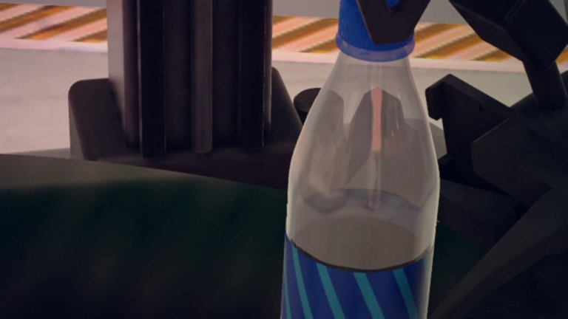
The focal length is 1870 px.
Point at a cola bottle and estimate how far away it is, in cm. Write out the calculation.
Pixel: (367, 273)
Opposite edges: (289, 174), (439, 183)
Size in the image = √((439 - 289)² + (183 - 174)²) = 150 px
True size ≈ 6.2 cm
Depth = focal length × true size / size in the image = 1870 × 6.2 / 150 = 77.3 cm
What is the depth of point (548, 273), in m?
0.791
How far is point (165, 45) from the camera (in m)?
1.253
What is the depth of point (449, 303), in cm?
77.2
